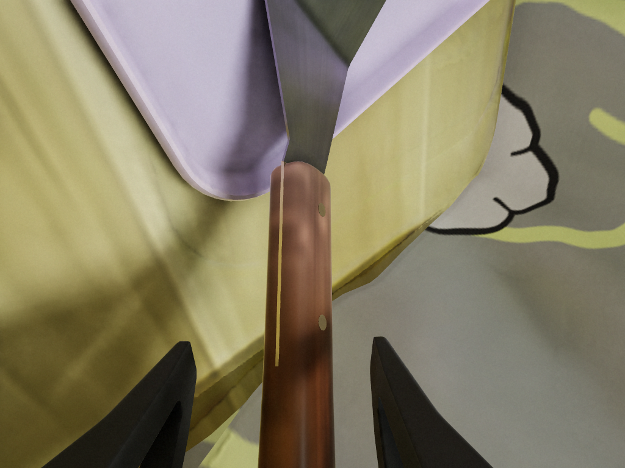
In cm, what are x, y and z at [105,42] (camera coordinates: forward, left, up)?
(11.1, 5.2, 4.8)

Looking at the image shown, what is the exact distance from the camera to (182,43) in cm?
13.4

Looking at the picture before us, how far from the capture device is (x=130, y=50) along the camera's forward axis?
123mm

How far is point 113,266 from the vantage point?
0.15 metres

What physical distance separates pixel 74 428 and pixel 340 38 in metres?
0.18

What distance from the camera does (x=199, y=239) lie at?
0.17 m

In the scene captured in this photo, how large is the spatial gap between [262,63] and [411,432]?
0.13m

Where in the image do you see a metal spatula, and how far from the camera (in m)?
(295, 398), 0.111 m

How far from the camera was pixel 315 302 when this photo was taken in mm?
123

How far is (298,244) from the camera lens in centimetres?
12.5

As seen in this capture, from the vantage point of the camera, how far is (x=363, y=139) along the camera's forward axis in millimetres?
222

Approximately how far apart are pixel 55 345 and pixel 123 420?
7.7 centimetres

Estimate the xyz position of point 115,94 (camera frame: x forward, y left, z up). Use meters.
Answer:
(0.129, 0.057, 0.040)

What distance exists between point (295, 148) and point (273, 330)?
5.6 cm

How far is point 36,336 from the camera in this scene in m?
0.14

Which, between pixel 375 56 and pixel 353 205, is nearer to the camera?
pixel 375 56

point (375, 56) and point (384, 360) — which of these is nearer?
point (384, 360)

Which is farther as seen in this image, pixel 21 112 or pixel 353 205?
pixel 353 205
